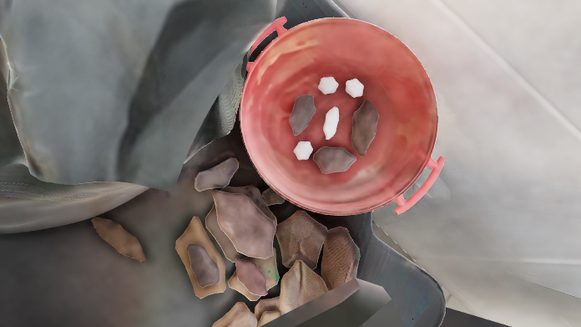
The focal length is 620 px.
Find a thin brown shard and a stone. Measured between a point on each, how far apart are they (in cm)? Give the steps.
Thin brown shard: pixel (106, 229), depth ~ 44.9 cm
Stone: pixel (327, 155), depth ~ 46.0 cm
Difference across the image ~ 16.9 cm
Depth difference = 46.0 - 44.9 = 1.1 cm
Distance = sqrt(difference across the image**2 + depth difference**2) = sqrt(16.9**2 + 1.1**2) = 16.9 cm
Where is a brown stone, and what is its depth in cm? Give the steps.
Position in the image: (292, 239)
Edge pixels: (289, 267), (307, 214)
Size in pixels = sqrt((307 - 289)**2 + (267 - 214)**2) = 56 px
Physical size ~ 4.1 cm
Depth = focal length * physical size / size in pixels = 620 * 4.1 / 56 = 45.4 cm
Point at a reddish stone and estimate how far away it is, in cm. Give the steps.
Position in the image: (256, 280)
Edge pixels: (236, 258), (265, 295)
Size in pixels = sqrt((265 - 236)**2 + (295 - 258)**2) = 47 px
Physical size ~ 3.3 cm
Depth = focal length * physical size / size in pixels = 620 * 3.3 / 47 = 43.5 cm
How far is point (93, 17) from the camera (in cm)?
25.5
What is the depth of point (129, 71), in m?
0.268
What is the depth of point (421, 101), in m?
0.458
